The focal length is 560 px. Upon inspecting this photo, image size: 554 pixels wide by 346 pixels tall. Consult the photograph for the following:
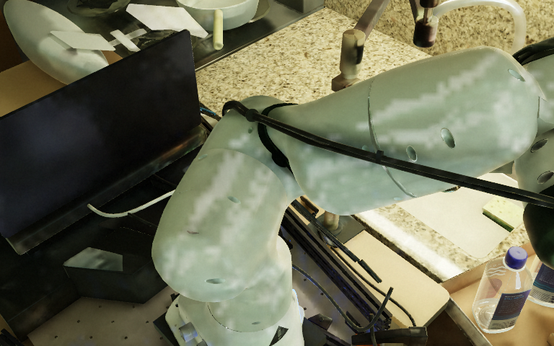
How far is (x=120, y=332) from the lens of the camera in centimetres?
89.8

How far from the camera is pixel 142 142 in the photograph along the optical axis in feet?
3.224

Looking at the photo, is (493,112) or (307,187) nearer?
(493,112)

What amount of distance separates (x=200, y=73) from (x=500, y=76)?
4.028 feet

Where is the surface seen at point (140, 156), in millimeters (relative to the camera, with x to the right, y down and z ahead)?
(-244, -29, 1003)

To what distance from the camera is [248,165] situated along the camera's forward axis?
21.33 inches

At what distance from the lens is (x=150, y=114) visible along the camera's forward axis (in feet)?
3.126

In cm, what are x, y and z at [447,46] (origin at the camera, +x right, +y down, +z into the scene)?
(45.5, -33.7, 149.4)

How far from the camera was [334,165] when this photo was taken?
45.7 centimetres

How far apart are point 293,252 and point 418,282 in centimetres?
22.1

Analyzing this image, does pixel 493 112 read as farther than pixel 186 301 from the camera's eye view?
No

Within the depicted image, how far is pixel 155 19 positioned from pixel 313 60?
0.449 metres

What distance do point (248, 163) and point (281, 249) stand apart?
0.152 m

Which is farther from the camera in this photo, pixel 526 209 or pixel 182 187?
pixel 182 187

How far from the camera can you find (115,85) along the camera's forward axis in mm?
856

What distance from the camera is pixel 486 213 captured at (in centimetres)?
131.3

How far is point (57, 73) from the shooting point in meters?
1.370
